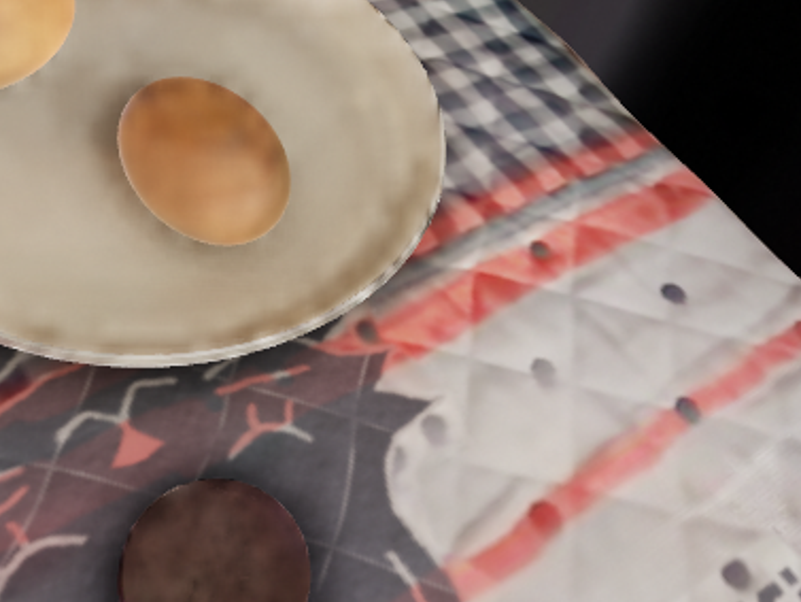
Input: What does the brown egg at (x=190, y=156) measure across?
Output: Roughly 2.2 inches
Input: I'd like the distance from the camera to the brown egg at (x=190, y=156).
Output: Roughly 10.1 inches
